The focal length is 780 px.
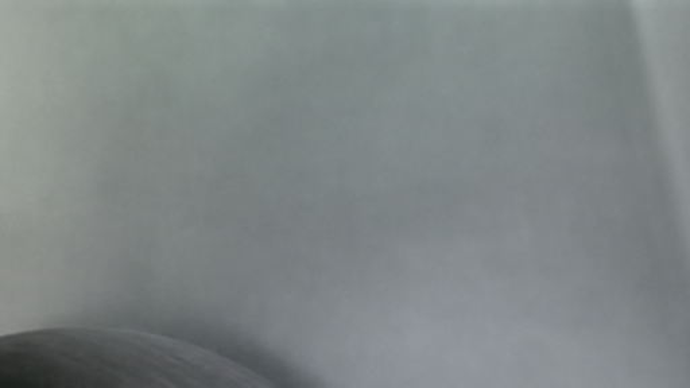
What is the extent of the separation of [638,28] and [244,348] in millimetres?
112

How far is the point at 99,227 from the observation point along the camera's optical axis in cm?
22.6

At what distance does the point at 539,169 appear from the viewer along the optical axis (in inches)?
5.72

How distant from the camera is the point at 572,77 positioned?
14.3cm

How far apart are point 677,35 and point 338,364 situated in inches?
3.68

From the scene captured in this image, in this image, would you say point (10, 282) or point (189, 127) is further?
point (10, 282)

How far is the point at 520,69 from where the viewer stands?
14.9 cm

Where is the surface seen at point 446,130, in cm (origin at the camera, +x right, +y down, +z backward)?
(2.1, -1.3, -15.8)

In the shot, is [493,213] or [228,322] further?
[228,322]

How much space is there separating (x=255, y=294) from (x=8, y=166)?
11.9cm

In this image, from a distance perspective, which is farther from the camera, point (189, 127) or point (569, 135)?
point (189, 127)

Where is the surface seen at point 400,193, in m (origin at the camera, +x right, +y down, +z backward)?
(0.012, 0.000, -0.163)

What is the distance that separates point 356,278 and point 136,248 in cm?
7.5

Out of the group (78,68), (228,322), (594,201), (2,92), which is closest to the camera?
(594,201)

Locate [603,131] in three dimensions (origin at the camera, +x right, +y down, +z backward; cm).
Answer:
(4.6, -1.1, -13.9)

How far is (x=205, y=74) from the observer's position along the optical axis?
0.667 ft

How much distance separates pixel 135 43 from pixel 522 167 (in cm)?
12.5

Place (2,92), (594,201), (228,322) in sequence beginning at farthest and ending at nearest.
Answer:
(2,92)
(228,322)
(594,201)

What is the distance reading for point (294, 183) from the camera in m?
0.182

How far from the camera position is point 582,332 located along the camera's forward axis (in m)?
0.138

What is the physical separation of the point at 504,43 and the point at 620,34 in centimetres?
2.2

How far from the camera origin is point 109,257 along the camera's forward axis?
8.71 inches

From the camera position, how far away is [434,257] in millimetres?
157
